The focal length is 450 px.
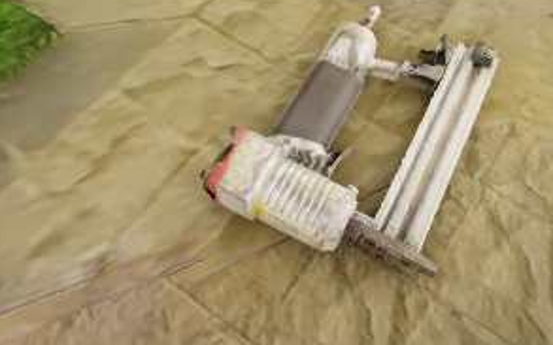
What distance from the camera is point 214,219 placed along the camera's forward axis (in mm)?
361

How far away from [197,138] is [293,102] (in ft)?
0.305

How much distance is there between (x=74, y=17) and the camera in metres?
0.453

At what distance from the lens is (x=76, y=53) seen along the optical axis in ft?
1.430

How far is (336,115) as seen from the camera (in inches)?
13.57

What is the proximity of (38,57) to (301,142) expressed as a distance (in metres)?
0.269

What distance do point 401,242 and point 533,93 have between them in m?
0.202

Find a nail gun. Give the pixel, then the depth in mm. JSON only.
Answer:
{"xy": [302, 189], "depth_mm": 308}

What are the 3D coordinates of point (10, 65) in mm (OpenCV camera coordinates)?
(-233, -96, 424)

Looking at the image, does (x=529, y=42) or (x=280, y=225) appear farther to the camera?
(x=529, y=42)

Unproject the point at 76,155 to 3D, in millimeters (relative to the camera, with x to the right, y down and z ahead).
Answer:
(-164, -15, 395)

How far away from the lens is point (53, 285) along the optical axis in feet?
1.160

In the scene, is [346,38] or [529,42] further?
[529,42]

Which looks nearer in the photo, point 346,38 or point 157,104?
point 346,38

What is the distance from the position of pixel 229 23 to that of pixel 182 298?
0.841 ft

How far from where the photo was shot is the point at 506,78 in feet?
1.262

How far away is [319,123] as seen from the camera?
33.9 centimetres

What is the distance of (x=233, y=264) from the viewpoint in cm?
34.6
